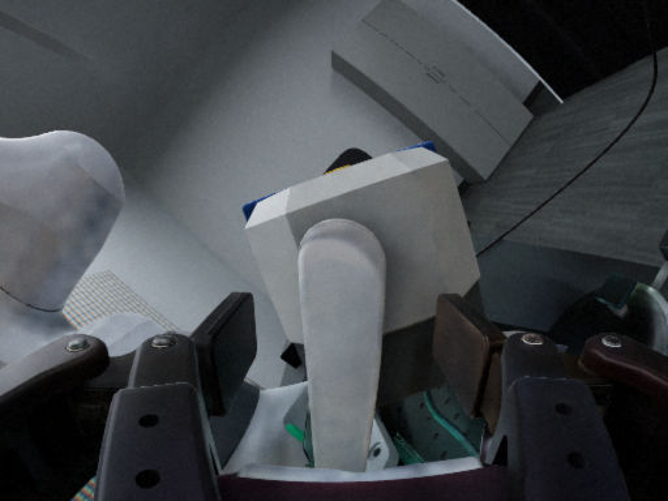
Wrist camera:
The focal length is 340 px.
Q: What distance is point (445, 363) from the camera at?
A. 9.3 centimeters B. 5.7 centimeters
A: A
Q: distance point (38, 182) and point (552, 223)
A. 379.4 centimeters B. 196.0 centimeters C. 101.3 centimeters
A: B
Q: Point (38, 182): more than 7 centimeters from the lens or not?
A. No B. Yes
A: B
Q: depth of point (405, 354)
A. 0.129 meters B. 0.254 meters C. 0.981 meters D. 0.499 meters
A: A
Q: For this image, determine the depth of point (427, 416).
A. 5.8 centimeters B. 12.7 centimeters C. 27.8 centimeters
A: C
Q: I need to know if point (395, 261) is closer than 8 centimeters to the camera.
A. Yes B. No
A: B
